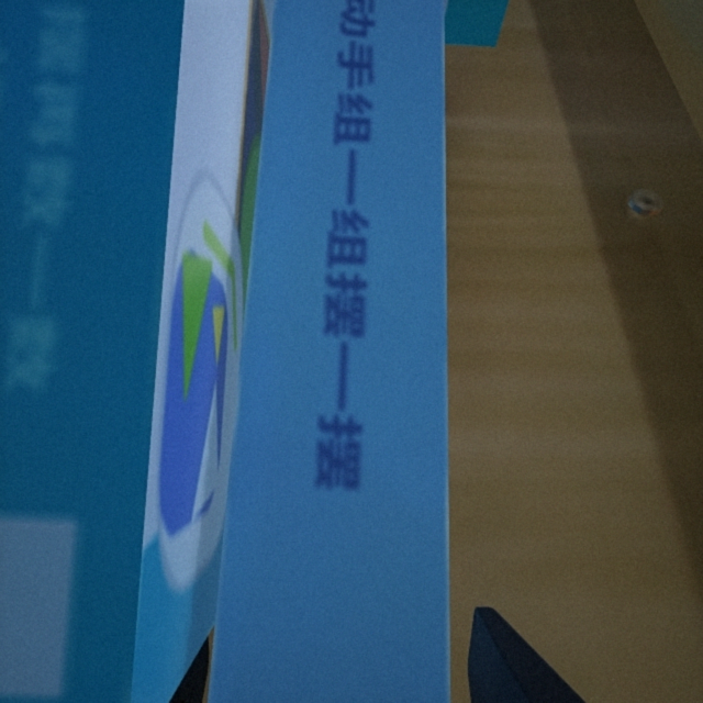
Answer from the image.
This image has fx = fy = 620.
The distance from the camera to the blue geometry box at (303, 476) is 7 cm.
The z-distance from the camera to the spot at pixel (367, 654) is 7 cm.
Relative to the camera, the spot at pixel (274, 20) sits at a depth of 9 cm.
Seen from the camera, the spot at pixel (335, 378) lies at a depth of 7 cm.
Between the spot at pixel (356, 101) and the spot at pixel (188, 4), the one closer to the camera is the spot at pixel (188, 4).
